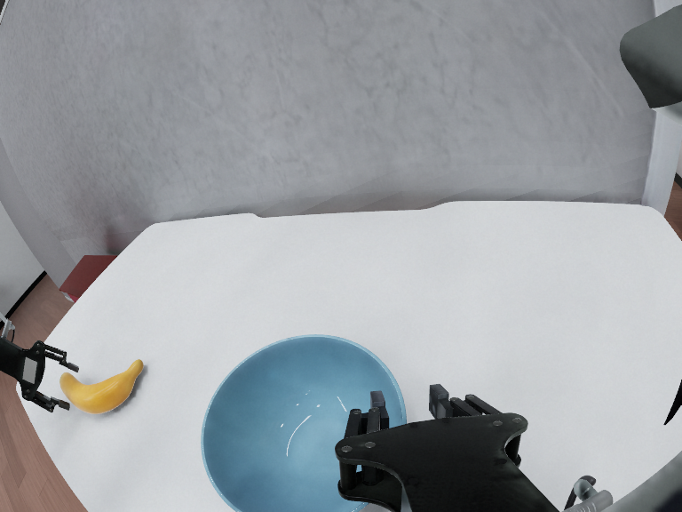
1. How far back from the lens is the yellow banana at (95, 396)? Use cm.
26.8 centimetres.
2. I'd like the distance from the camera to pixel (590, 480). Use cm.
6.3 centimetres.
3. Is the distance from the camera to pixel (551, 18) smaller than the distance from the camera to pixel (155, 502)?
No.
4. Could you figure out which of pixel (357, 367) and pixel (157, 302) is farther away?
Pixel (157, 302).
5. What depth does the camera see pixel (218, 428) at? Use cm.
19.6 centimetres.
